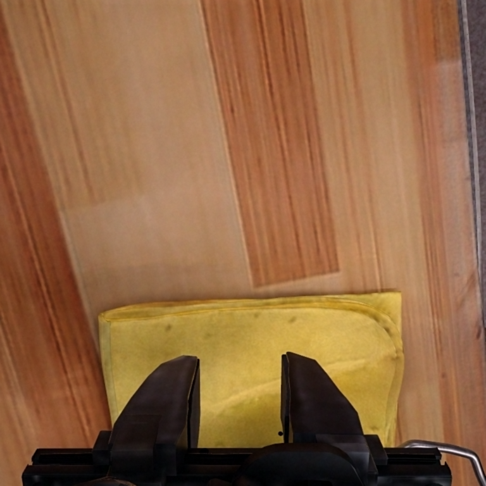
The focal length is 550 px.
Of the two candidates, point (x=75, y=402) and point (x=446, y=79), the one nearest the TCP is point (x=75, y=402).
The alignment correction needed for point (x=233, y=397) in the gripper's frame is 0.3 cm left and 1.9 cm down.
